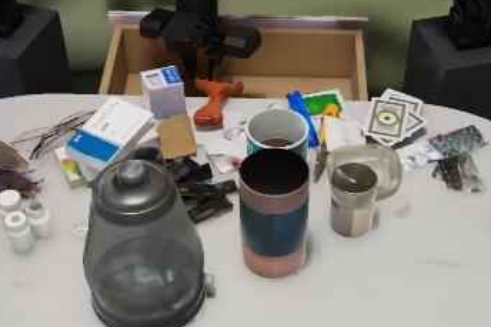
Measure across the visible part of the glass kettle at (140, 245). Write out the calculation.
Real size: about 13.0 cm
Edges: (82, 266), (195, 226)
Apparent size = sqrt((195 - 82)^2 + (266 - 226)^2) = 120 px
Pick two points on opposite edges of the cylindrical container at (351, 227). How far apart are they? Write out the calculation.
Real size: about 5.4 cm
Edges: (329, 216), (372, 219)
Apparent size = sqrt((372 - 329)^2 + (219 - 216)^2) = 43 px
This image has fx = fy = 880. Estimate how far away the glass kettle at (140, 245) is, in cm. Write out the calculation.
Distance from the camera = focal length * real size / apparent size = 880 * 13.0 / 120 = 95.3 cm
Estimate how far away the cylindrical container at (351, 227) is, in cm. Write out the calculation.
Distance from the camera = focal length * real size / apparent size = 880 * 5.4 / 43 = 110.5 cm
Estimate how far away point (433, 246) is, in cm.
111.5
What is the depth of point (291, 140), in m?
1.18
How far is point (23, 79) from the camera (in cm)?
138.4
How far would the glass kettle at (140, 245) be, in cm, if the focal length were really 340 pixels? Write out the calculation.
Distance from the camera = focal length * real size / apparent size = 340 * 13.0 / 120 = 36.8 cm
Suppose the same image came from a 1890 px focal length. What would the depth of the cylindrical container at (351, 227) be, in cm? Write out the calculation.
Distance from the camera = focal length * real size / apparent size = 1890 * 5.4 / 43 = 237.3 cm
